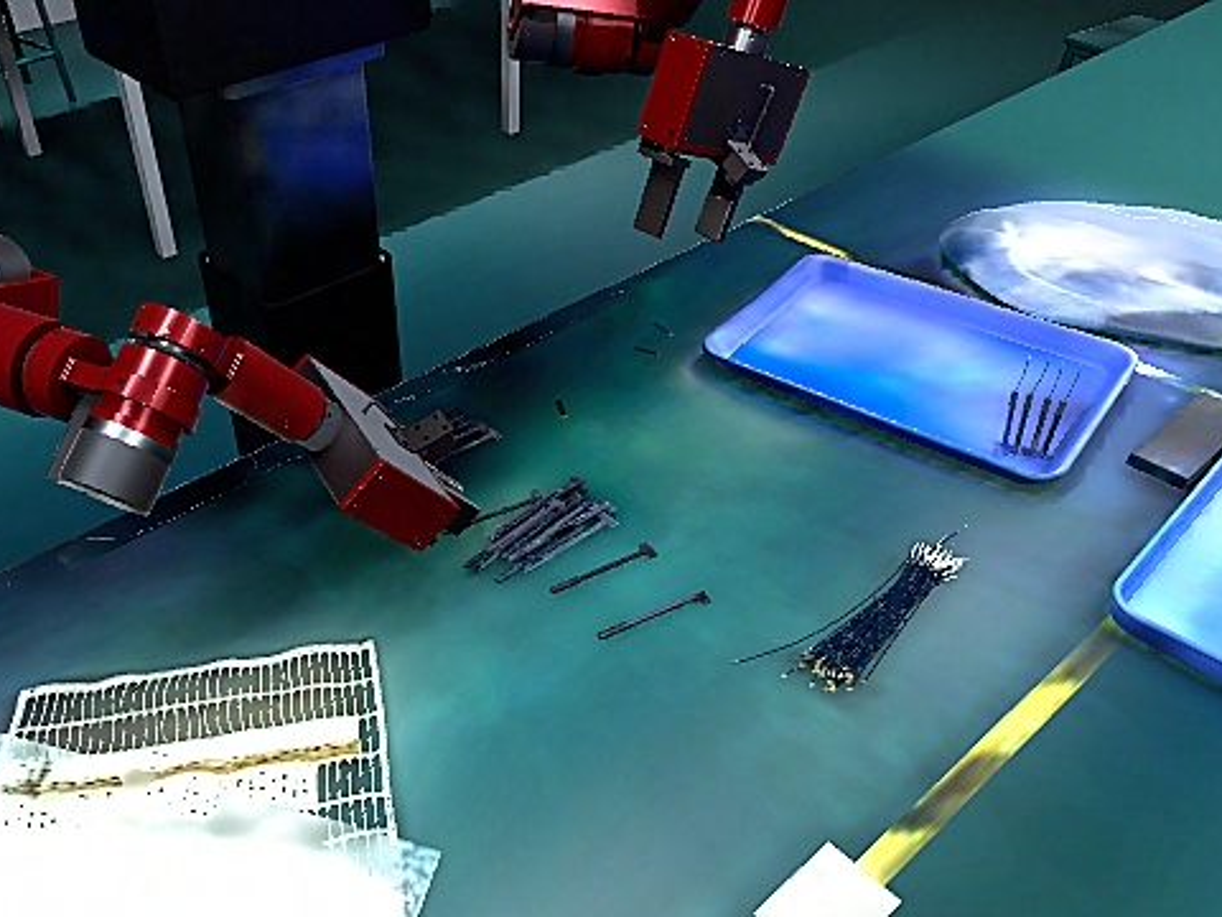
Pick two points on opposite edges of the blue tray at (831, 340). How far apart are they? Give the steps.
Real size ≈ 34.0 cm
Opposite edges: (736, 310), (1099, 422)
Apparent size = sqrt((1099 - 736)^2 + (422 - 310)^2) = 380 px
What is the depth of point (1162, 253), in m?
1.14
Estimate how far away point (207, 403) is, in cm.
236.5
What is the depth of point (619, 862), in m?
0.65
